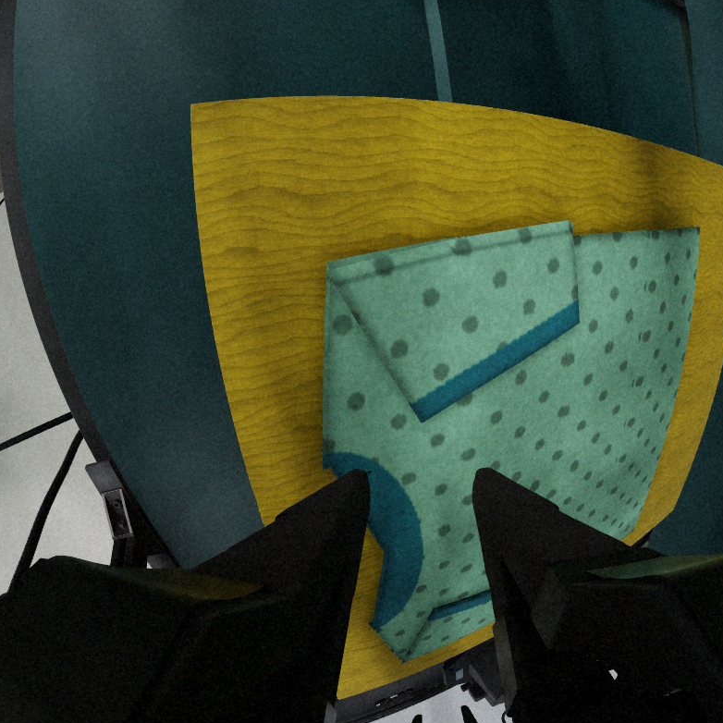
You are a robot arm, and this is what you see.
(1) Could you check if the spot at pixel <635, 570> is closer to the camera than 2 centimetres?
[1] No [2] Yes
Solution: 1
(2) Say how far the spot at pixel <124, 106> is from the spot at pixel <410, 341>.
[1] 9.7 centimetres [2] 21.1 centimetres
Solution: 2
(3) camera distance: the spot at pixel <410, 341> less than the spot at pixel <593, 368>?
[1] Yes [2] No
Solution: 1
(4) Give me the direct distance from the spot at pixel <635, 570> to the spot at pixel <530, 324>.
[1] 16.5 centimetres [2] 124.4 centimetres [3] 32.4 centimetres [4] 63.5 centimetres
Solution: 1
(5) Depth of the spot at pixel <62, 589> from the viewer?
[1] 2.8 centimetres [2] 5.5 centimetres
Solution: 1
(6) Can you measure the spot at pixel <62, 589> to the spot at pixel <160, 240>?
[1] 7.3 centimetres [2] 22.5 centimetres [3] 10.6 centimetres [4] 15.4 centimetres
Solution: 2
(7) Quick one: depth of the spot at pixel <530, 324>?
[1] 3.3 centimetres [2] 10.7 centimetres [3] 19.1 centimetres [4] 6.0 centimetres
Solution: 3
